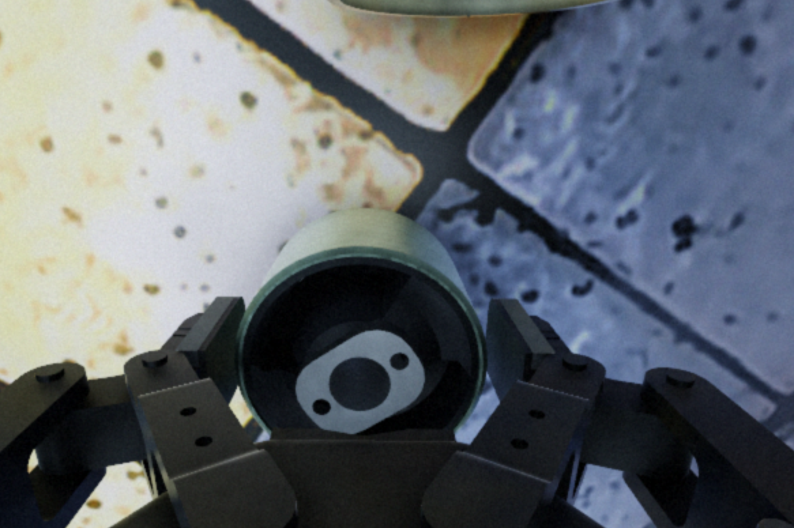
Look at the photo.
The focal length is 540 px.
### How big is the sideways gap from the hand to the spot at pixel (79,305), and which way?
(a) 9.8 centimetres to the right (b) 9.8 centimetres to the left
b

### In the camera on the hand, the spot at pixel (748,25) is how much up or down from the gripper center line?
(a) 8.1 centimetres up (b) 8.1 centimetres down
a

### Please estimate how far the spot at pixel (79,305) lies ahead of the gripper tips along its pointing axis.
(a) 3.7 centimetres (b) 2.6 centimetres
b

### Distance from the jaw tips to the spot at pixel (748,25) along the approach axis?
(a) 11.6 centimetres (b) 5.4 centimetres (c) 2.5 centimetres (d) 25.0 centimetres
c

